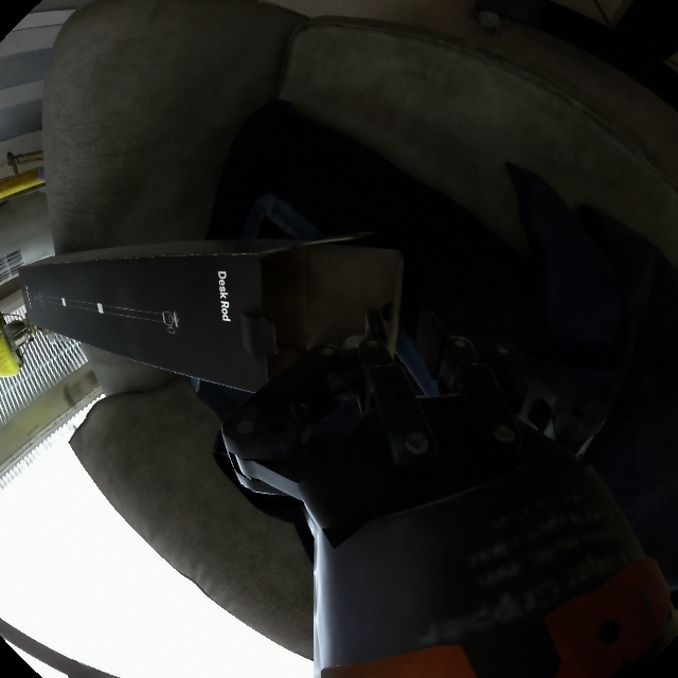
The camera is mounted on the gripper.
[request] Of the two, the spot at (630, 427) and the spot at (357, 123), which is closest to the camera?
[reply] spot at (630, 427)
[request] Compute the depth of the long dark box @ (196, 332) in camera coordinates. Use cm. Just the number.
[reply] 18.3
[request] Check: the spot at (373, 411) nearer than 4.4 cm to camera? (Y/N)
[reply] N.
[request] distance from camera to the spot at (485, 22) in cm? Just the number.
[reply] 33.2
